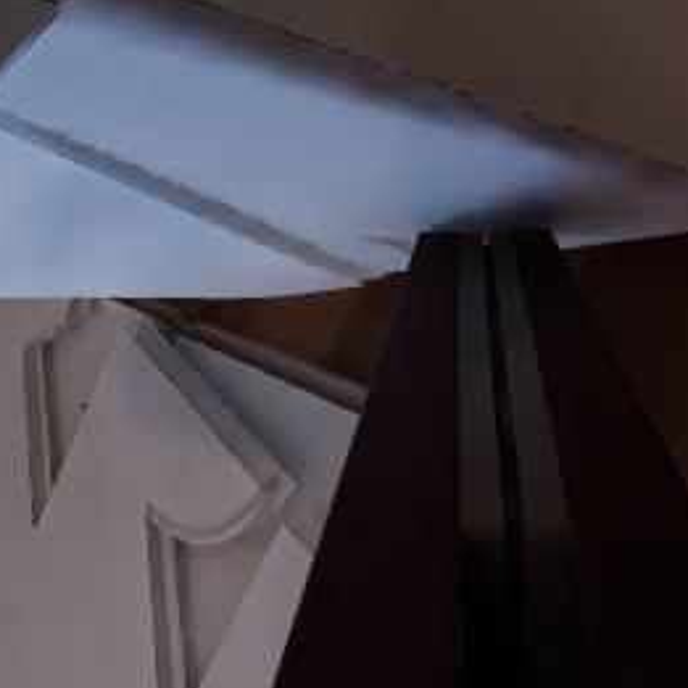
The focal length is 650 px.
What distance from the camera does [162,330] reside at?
16.7 centimetres

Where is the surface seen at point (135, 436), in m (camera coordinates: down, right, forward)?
(0.018, -0.044, 0.166)

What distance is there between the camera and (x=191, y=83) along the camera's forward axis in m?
0.023

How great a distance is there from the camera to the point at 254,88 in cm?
2.3

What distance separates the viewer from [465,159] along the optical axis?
0.107 feet

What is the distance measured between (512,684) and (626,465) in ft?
0.045

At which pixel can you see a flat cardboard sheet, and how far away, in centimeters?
[267,473], 14.0 centimeters

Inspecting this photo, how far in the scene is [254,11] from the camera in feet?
0.065

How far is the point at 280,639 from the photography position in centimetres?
13.6

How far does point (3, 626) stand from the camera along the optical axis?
207 mm

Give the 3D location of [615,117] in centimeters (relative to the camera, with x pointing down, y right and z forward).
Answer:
(-1.3, 1.6, 3.3)

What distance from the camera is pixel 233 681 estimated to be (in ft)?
0.477

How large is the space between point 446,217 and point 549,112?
2.2 cm

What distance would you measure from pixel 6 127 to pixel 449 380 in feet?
0.082
